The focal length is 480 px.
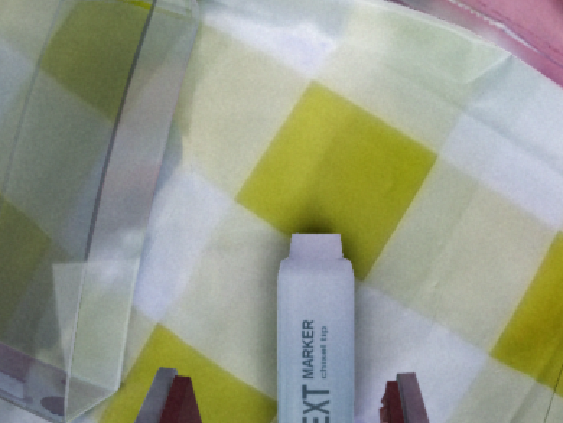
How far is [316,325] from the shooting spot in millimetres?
152

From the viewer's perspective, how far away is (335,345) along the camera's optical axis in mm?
152

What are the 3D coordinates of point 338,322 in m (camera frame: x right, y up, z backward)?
(0.018, -0.036, -0.152)

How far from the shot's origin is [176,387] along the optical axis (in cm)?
8.5

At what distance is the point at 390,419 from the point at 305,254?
0.273 ft

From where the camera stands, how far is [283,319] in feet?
0.506

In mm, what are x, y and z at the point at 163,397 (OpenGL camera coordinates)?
(-22, -34, -82)

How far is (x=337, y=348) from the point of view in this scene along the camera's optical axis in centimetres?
15.2

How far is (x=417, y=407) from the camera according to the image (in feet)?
0.251

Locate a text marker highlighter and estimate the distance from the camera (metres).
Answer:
(306, 415), 0.150 metres

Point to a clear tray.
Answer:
(84, 93)

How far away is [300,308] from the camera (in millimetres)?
153

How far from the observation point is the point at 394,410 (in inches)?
3.05

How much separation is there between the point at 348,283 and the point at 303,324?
0.020 m
